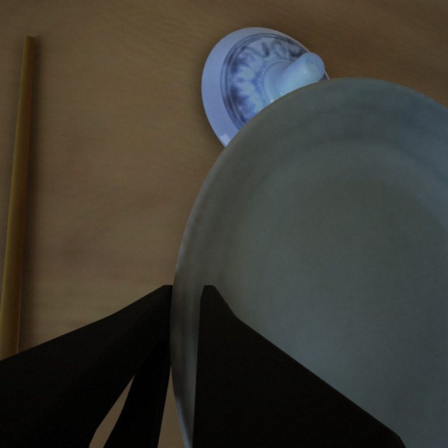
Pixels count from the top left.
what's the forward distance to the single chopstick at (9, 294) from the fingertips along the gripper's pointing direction about 2.6 centimetres
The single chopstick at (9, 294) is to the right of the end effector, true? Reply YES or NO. NO
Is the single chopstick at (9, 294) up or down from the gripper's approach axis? down
